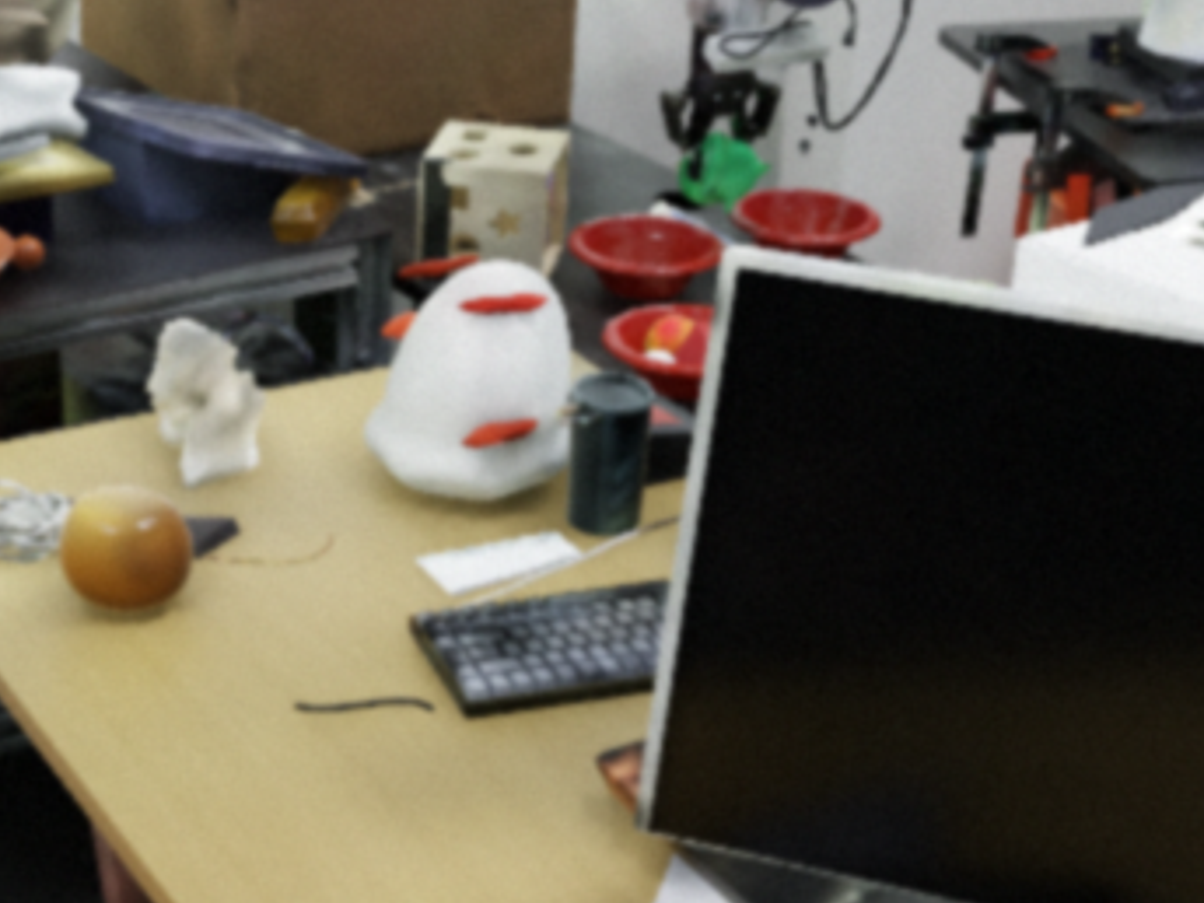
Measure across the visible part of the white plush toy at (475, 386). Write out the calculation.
Physical size ~ 21.1 cm
Edges: (457, 496), (496, 263)
Size in the image = sqrt((496 - 457)**2 + (496 - 263)**2) = 236 px
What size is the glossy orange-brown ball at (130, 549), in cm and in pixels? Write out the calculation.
Physical size ~ 10.9 cm
Edges: (60, 549), (192, 549)
Size in the image = 192 - 60 = 132 px
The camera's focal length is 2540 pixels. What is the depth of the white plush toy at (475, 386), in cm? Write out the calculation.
Distance from the camera = focal length * physical size / size in the image = 2540 * 21.1 / 236 = 227.1 cm
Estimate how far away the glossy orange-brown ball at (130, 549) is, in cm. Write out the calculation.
Distance from the camera = focal length * physical size / size in the image = 2540 * 10.9 / 132 = 209.7 cm
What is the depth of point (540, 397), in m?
2.283
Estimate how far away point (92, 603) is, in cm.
213.2
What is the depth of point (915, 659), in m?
1.634
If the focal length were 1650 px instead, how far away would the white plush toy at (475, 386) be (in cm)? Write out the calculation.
Distance from the camera = focal length * physical size / size in the image = 1650 * 21.1 / 236 = 147.5 cm
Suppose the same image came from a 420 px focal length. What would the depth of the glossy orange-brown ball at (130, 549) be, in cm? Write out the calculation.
Distance from the camera = focal length * physical size / size in the image = 420 * 10.9 / 132 = 34.7 cm
